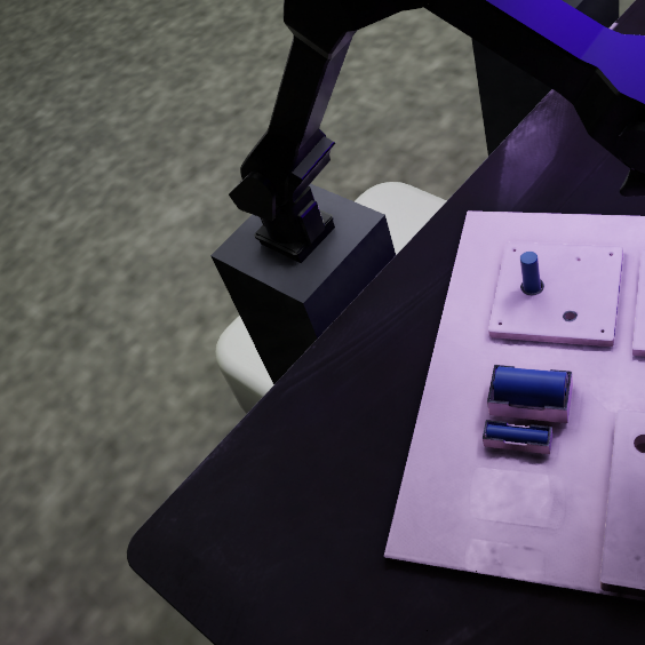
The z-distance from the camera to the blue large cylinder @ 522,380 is 0.79 m.
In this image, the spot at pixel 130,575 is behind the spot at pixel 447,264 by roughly 0.72 m.
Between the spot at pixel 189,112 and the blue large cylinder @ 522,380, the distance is 1.86 m.
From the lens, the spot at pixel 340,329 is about 0.92 m away.
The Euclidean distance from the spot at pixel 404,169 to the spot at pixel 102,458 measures 0.92 m.
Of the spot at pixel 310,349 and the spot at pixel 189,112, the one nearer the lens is the spot at pixel 310,349.
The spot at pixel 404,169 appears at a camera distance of 2.14 m.
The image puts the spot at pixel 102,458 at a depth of 1.84 m.
